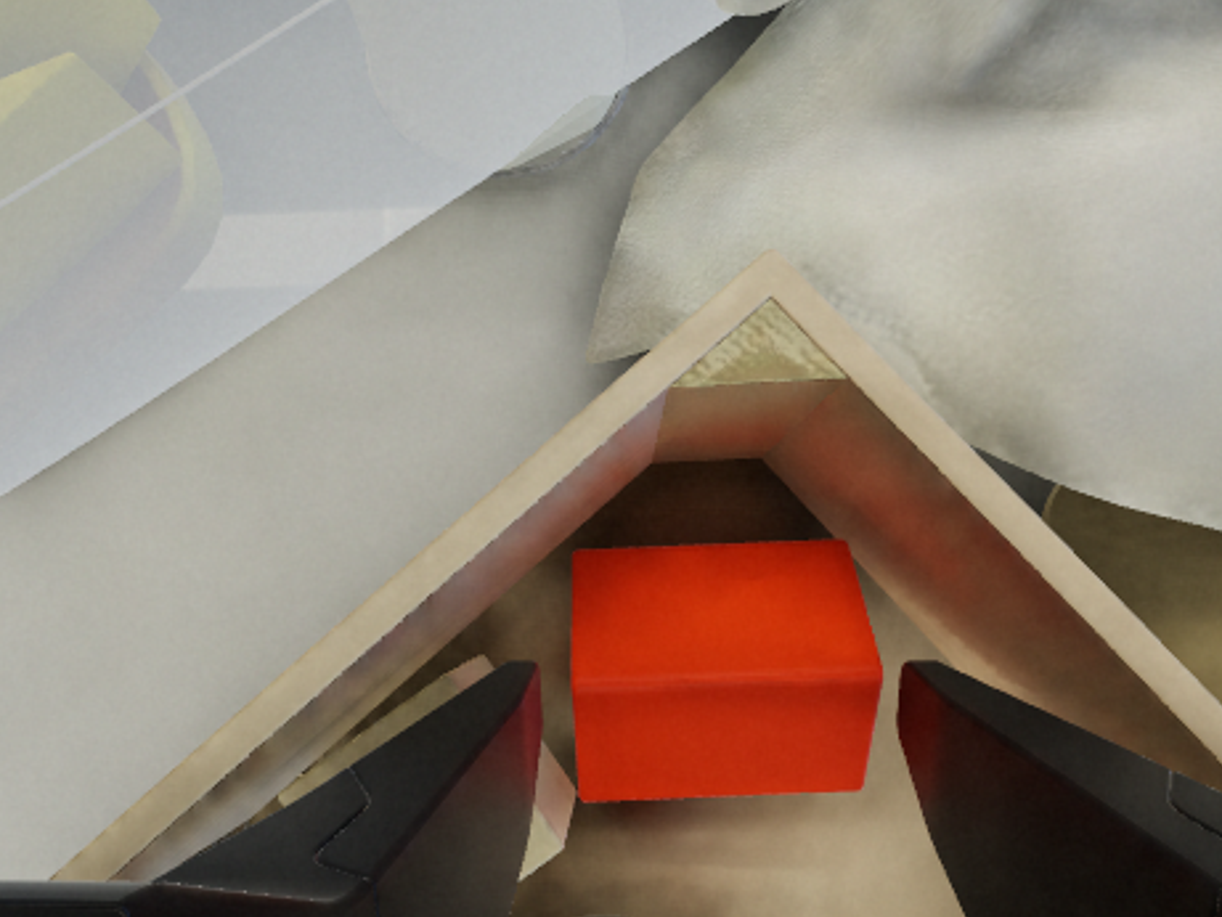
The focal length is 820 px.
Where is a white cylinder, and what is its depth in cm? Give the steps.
Location: (568, 128)
Edges: (519, 177), (630, 85)
Size in pixels = √((630 − 519)² + (177 − 85)²) = 144 px
Real size ≈ 2.7 cm
Distance from the camera = focal length × real size ÷ size in pixels = 820 × 2.7 ÷ 144 = 15.4 cm
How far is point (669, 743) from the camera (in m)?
0.111
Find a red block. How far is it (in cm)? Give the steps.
Location: (804, 685)
Edges: (570, 676), (882, 663)
Size in pixels = √((882 − 570)² + (676 − 663)²) = 312 px
Real size ≈ 4.0 cm
Distance from the camera = focal length × real size ÷ size in pixels = 820 × 4.0 ÷ 312 = 10.5 cm
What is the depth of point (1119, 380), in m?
0.091
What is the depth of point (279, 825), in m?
0.063
